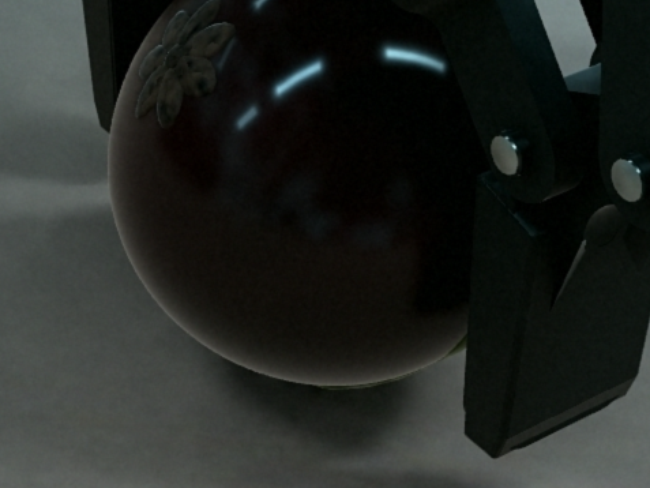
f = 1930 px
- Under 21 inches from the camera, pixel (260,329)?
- yep
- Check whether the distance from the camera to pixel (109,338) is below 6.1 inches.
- nope
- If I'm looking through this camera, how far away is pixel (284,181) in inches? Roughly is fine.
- around 9 inches
